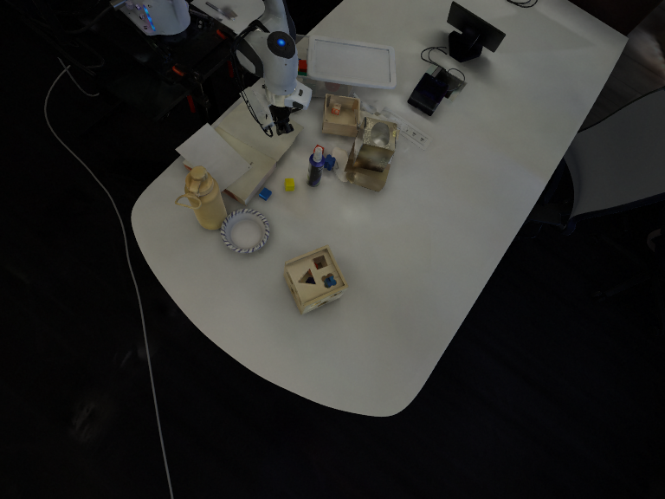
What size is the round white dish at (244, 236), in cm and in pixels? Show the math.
Physical size ≈ 14.9 cm
Opposite edges: (221, 230), (269, 230)
Size in pixels = 269 − 221 = 48 px
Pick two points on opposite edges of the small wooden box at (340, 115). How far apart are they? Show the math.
Physical size ≈ 14.9 cm
Opposite edges: (338, 134), (343, 96)
Size in pixels = √((343 − 338)² + (134 − 96)²) = 38 px
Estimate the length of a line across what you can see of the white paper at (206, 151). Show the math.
Physical size ≈ 21.4 cm
Opposite edges: (191, 136), (235, 180)
Size in pixels = √((235 − 191)² + (180 − 136)²) = 62 px
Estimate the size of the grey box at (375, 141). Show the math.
Physical size ≈ 16.4 cm
Opposite edges: (370, 169), (380, 120)
Size in pixels = √((380 − 370)² + (169 − 120)²) = 50 px
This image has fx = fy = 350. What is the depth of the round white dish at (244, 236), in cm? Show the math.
Distance from the camera = focal length × physical size / size in pixels = 350 × 14.9 / 48 = 108.6 cm
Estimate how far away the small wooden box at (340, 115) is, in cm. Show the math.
Distance from the camera = focal length × physical size / size in pixels = 350 × 14.9 / 38 = 137.2 cm
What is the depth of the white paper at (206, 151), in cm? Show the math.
Distance from the camera = focal length × physical size / size in pixels = 350 × 21.4 / 62 = 120.8 cm
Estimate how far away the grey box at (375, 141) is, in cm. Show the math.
Distance from the camera = focal length × physical size / size in pixels = 350 × 16.4 / 50 = 114.8 cm
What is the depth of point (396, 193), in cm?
127.3
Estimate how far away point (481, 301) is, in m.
2.000
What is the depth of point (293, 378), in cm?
101.0
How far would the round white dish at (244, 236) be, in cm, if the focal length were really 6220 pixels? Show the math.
Distance from the camera = focal length × physical size / size in pixels = 6220 × 14.9 / 48 = 1930.8 cm
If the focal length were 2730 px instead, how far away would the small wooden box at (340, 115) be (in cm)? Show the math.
Distance from the camera = focal length × physical size / size in pixels = 2730 × 14.9 / 38 = 1070.4 cm
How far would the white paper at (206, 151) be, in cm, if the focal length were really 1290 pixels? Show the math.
Distance from the camera = focal length × physical size / size in pixels = 1290 × 21.4 / 62 = 445.3 cm
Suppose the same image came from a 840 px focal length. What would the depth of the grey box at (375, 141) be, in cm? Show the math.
Distance from the camera = focal length × physical size / size in pixels = 840 × 16.4 / 50 = 275.5 cm
